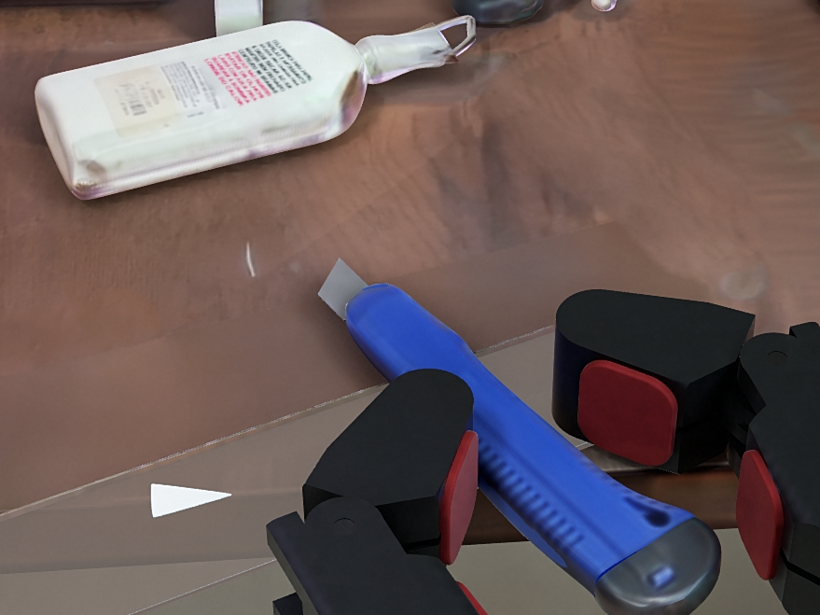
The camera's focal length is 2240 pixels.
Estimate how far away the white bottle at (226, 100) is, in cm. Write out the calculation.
Physical span ≈ 10.9 cm
Edge pixels: (46, 142), (366, 68)
Span in the image = √((366 - 46)² + (142 - 68)²) = 328 px
Distance = focal length × physical span / span in the image = 2240 × 10.9 / 328 = 74.4 cm
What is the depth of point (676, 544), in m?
0.620
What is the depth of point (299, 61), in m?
0.747
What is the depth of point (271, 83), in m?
0.740
